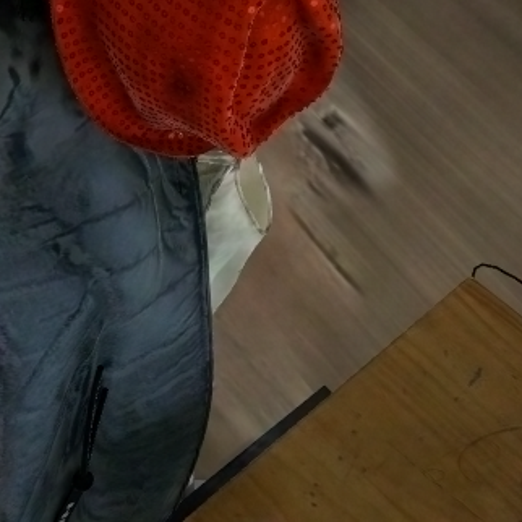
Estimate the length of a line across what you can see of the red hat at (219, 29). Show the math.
True size ~ 17.8 cm
Edge pixels: (53, 29), (340, 29)
Apparent size = 340 - 53 = 287 px
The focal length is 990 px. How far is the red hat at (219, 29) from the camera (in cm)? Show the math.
Depth = focal length * true size / apparent size = 990 * 17.8 / 287 = 61.4 cm
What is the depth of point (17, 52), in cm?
67.6
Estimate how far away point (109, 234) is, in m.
0.797
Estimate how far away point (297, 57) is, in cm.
63.9
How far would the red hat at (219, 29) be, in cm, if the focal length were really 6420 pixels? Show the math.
Depth = focal length * true size / apparent size = 6420 * 17.8 / 287 = 398.2 cm
